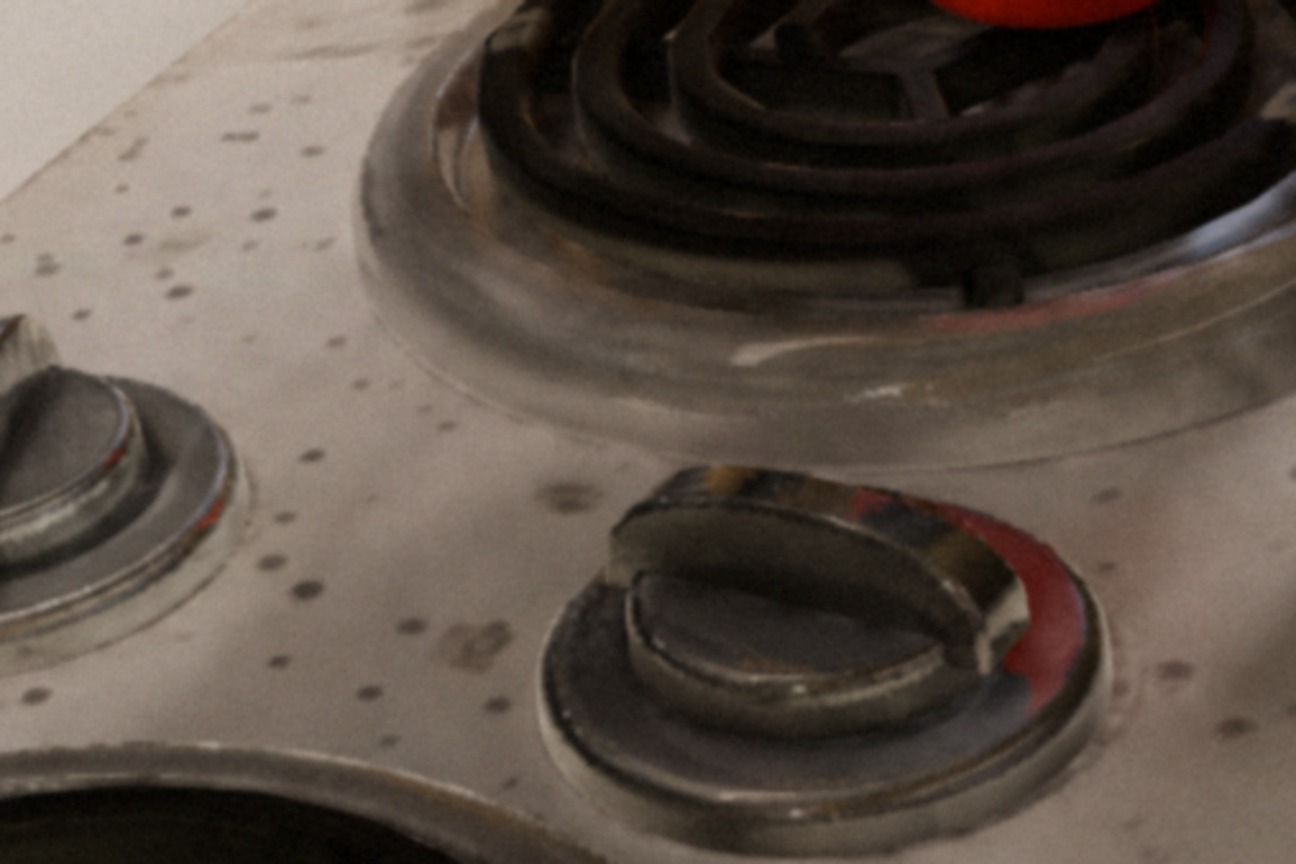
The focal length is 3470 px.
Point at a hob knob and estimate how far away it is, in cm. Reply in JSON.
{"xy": [906, 612], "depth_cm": 31.0}
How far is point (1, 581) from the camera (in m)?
0.35
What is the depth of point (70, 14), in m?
1.95
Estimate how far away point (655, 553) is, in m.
0.32
